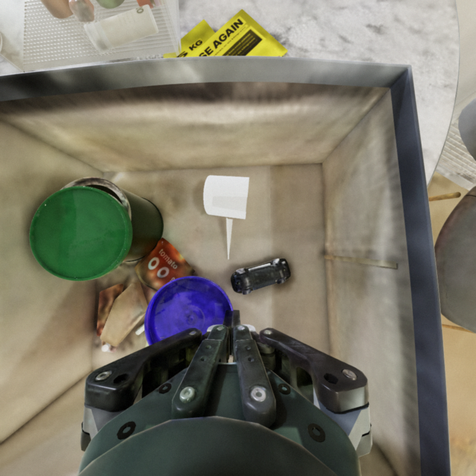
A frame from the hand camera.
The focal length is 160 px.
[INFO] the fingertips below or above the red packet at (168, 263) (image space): below
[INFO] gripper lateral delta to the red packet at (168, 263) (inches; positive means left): +3.3
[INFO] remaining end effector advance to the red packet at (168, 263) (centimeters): 4.1
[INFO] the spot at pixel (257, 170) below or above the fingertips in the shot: above
